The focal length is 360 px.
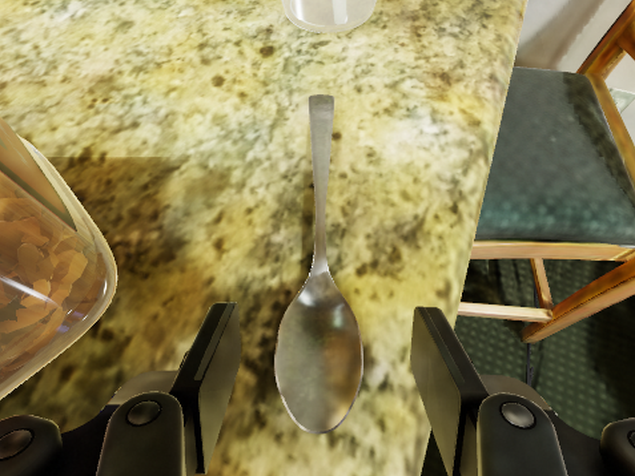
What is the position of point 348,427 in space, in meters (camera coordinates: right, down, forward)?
(0.012, 0.068, 0.142)

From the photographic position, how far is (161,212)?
0.182 m

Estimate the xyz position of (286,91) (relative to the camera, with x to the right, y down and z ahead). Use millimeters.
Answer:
(-19, -92, 219)

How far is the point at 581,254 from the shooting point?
0.622 metres

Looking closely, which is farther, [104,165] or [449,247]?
[104,165]

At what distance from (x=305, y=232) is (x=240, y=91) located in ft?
0.351

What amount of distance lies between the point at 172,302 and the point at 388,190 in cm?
11.4

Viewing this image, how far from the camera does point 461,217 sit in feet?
0.586

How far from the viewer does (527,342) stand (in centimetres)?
108.3

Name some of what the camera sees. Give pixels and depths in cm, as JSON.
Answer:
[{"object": "wooden chair", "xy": [581, 201], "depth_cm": 56.7}, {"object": "metal spoon", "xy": [316, 342], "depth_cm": 15.2}]

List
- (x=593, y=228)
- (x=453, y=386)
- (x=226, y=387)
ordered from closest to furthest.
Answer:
(x=453, y=386) < (x=226, y=387) < (x=593, y=228)

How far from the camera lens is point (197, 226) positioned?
0.178 meters

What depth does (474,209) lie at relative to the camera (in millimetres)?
184

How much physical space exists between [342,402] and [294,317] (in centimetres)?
3.7

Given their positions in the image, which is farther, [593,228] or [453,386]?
[593,228]

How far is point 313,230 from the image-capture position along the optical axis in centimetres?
17.6

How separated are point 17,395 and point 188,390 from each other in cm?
11.7

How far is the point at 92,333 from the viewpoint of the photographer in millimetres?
158
